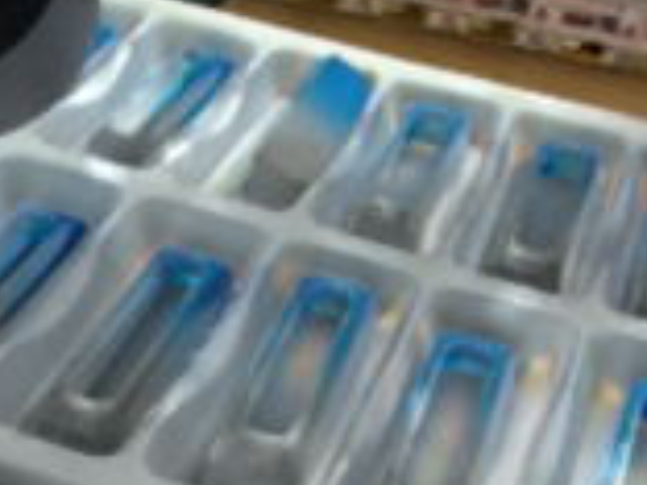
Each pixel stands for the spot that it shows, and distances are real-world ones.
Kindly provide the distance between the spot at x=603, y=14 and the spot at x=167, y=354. 38.1 centimetres
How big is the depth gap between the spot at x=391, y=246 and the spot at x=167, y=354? 5.7 centimetres
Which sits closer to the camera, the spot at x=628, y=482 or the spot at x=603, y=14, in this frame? The spot at x=628, y=482
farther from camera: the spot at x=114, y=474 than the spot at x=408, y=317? No
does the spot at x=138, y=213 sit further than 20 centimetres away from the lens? Yes
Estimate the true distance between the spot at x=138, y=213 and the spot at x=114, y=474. 10.8 centimetres
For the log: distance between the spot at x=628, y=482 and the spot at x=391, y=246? 10.9 centimetres
